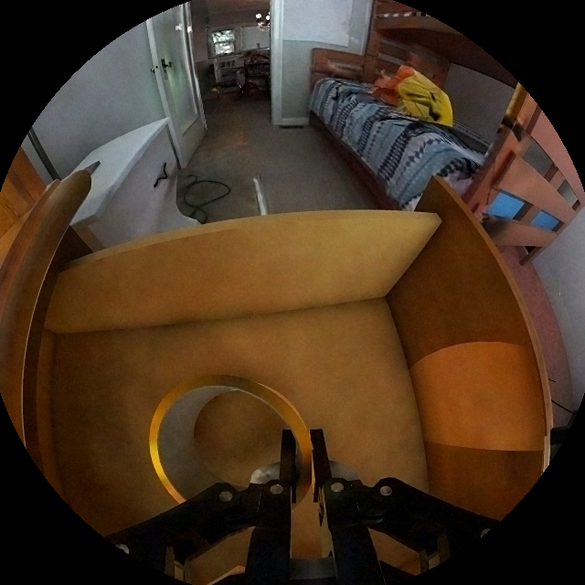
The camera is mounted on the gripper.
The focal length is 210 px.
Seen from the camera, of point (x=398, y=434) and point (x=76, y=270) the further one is point (x=398, y=434).
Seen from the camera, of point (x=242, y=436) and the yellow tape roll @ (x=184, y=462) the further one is point (x=242, y=436).
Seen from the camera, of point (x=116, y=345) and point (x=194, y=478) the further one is point (x=116, y=345).
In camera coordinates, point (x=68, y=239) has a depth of 8.8 cm.
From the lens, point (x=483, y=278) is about 8.3 cm away.
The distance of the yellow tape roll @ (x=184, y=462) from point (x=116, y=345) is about 14.4 cm.
